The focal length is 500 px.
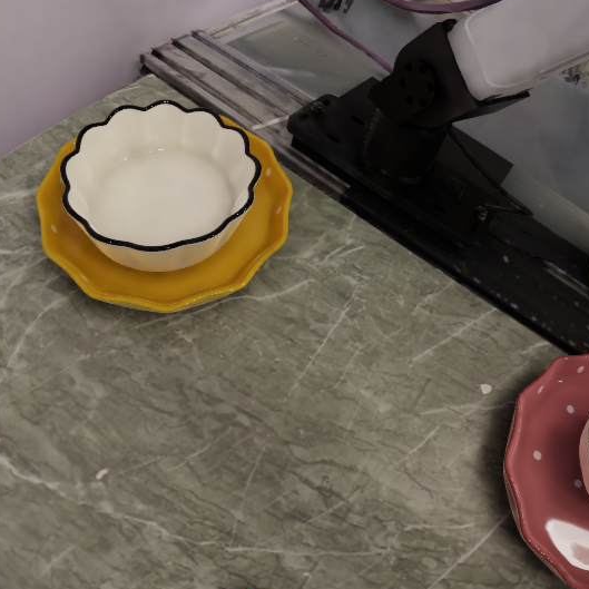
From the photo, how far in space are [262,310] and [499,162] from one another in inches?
11.22

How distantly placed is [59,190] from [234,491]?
248mm

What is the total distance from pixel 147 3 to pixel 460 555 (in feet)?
1.839

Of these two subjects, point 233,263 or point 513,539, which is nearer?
point 513,539

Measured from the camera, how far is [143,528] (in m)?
0.260

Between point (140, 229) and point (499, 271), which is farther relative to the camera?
point (499, 271)

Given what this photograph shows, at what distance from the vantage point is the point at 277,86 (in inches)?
19.46

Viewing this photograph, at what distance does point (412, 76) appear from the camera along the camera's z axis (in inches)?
11.95

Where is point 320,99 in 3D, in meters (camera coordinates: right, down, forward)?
(0.020, -0.183, 0.443)

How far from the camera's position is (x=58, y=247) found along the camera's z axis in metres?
0.327

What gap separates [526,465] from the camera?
11.69 inches

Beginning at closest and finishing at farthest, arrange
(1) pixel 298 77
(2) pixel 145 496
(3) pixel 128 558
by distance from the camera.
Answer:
(3) pixel 128 558 → (2) pixel 145 496 → (1) pixel 298 77

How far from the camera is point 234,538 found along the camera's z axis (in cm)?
26.6

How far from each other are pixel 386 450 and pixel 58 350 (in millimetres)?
221

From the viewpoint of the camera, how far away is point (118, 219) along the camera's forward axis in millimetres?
344

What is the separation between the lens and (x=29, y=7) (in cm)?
34.2

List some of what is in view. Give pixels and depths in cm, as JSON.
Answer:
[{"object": "white scalloped bowl", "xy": [156, 162], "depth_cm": 37.8}]

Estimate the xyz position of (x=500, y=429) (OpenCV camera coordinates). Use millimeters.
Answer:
(140, 100, 322)
